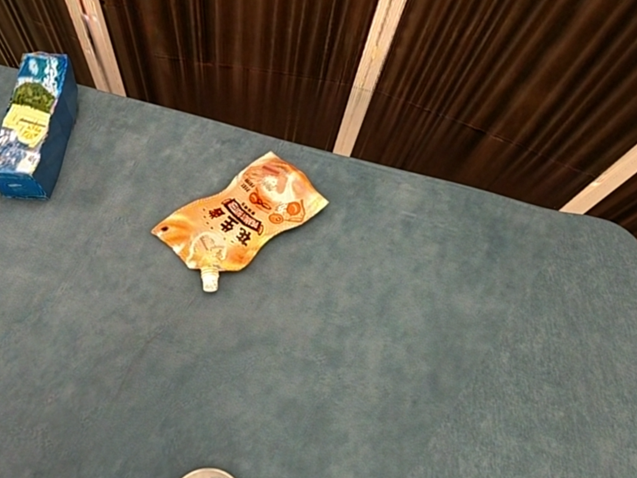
Q1. The long blue box at pixel (34, 109) — depth? [cm] A rough figure will do.
A1. Roughly 46 cm from the viewpoint.

Q2. Between the point at (22, 443) and the orange spout pouch at pixel (253, 214), which is further from where the shot was taken?
A2. The orange spout pouch at pixel (253, 214) is deeper.

Q3. Let me know the depth of the point at (142, 279). [cm] A rough figure will do.
A3. Around 44 cm.

